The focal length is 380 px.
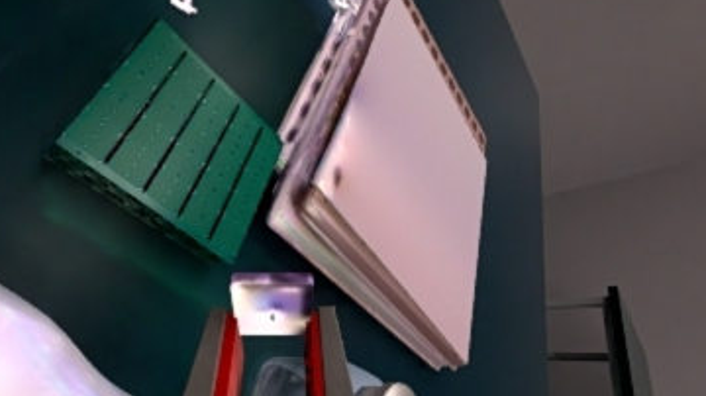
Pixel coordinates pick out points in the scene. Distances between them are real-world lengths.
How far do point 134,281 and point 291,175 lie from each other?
156mm

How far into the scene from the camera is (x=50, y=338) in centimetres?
13.5

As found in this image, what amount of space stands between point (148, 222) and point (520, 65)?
4.765 ft

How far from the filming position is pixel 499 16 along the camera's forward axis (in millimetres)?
1343

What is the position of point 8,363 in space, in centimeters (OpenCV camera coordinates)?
(-14.2, 6.8, 12.2)

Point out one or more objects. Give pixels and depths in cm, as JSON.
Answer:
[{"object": "stacked trays", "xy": [302, 95], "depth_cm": 39.6}, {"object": "flat cover", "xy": [410, 153], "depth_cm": 46.9}, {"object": "tray", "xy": [326, 220], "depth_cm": 31.3}, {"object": "square component", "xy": [275, 304], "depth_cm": 9.3}, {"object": "green board", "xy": [126, 167], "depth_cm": 19.4}]

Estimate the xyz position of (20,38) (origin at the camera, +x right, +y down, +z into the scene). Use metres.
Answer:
(-0.193, -0.091, 0.198)

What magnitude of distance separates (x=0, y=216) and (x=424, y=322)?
366 millimetres

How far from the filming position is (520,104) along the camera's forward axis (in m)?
1.296

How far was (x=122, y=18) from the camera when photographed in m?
0.257

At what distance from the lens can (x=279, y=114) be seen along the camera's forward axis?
36.7cm

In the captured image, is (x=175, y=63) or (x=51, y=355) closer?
(x=51, y=355)

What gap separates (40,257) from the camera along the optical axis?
0.171 metres

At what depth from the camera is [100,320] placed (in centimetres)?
18.6

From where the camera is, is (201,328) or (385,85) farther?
(385,85)

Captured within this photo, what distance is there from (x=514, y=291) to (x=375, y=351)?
1.706ft

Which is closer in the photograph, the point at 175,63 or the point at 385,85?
the point at 175,63

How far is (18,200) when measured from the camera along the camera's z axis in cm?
17.2
